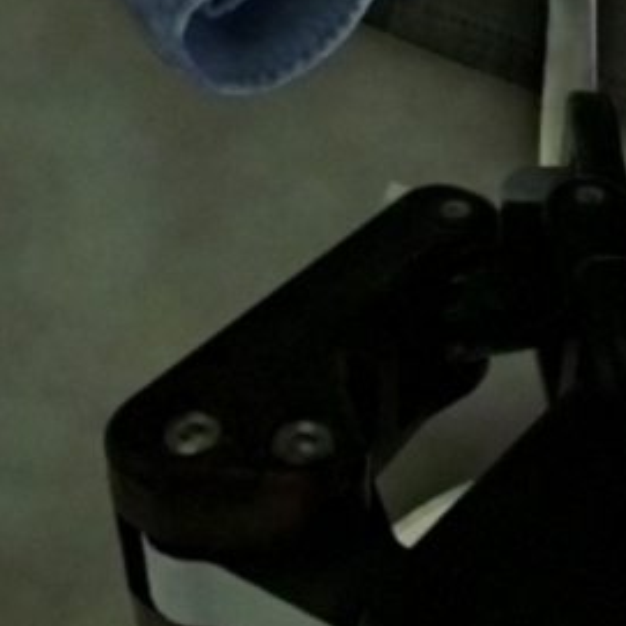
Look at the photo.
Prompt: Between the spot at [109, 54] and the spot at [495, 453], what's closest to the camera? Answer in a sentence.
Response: The nearer to the camera, of the spot at [109, 54] and the spot at [495, 453], is the spot at [109, 54].

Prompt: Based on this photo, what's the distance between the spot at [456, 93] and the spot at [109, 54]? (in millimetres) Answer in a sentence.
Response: The actual distance between the spot at [456, 93] and the spot at [109, 54] is close to 95 millimeters.

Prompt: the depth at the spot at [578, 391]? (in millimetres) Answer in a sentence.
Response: Looking through the camera, the spot at [578, 391] is about 94 millimeters away.

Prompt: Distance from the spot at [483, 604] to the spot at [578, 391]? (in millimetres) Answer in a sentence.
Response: Measured in 3D, the distance from the spot at [578, 391] to the spot at [483, 604] is 27 millimeters.

